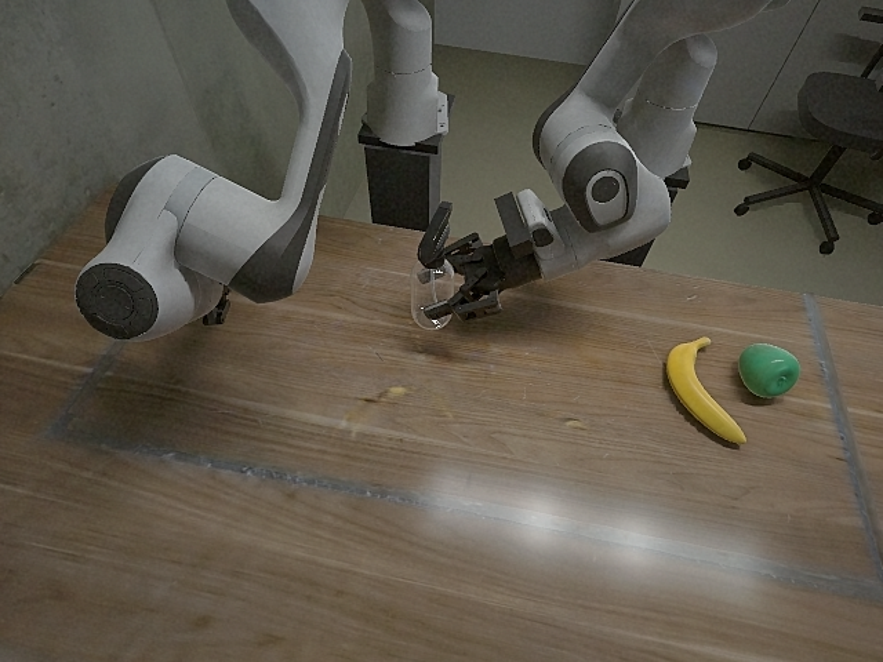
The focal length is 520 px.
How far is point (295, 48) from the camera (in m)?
0.460
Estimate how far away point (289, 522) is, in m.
0.615
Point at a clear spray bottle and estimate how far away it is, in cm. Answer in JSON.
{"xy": [432, 290], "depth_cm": 69.2}
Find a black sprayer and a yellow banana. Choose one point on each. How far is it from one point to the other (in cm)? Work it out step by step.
Black sprayer: pixel (435, 247), depth ≈ 64.6 cm
Yellow banana: pixel (715, 418), depth ≈ 68.3 cm
Offset across the image ≈ 43.1 cm
Depth offset = 68.3 − 64.6 = 3.7 cm
Straight-line distance = √(offset across the image² + depth offset²) = √(43.1² + 3.7²) = 43.3 cm
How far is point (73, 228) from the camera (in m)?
0.903
